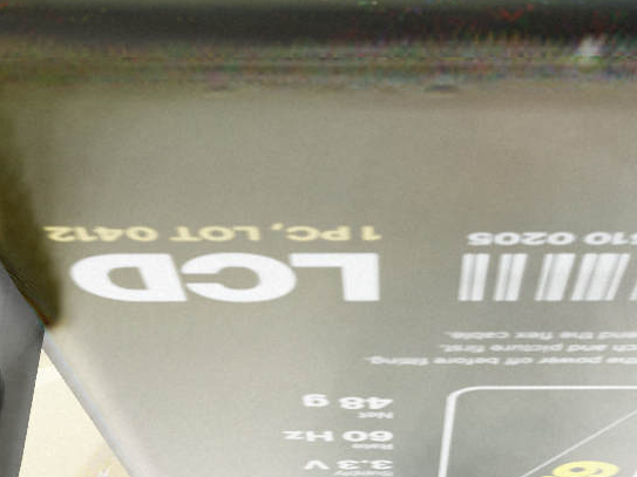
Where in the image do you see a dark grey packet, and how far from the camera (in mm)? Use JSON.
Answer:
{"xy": [395, 172], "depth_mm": 93}

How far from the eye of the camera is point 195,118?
8.7 centimetres

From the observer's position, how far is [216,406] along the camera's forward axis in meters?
0.142

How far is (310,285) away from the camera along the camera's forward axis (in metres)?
0.112

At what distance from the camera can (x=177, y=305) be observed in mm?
117

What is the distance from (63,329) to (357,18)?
0.060m

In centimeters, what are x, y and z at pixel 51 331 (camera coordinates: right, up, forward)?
(-3.1, -1.1, 13.1)

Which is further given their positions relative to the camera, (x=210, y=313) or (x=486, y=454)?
(x=486, y=454)

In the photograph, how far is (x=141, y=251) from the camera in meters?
0.107

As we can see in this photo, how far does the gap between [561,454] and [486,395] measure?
0.085 ft

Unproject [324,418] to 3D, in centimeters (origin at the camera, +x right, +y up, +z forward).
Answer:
(0.1, -2.4, 14.6)

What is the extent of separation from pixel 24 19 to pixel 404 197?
1.36 inches

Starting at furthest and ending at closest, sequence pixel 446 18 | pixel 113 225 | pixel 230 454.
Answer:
pixel 230 454 > pixel 113 225 > pixel 446 18

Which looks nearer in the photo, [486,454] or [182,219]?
[182,219]

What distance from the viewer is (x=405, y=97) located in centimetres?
8.4

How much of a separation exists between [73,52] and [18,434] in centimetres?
5.6

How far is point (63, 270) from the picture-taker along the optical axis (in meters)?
0.110

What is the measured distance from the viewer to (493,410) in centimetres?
14.2
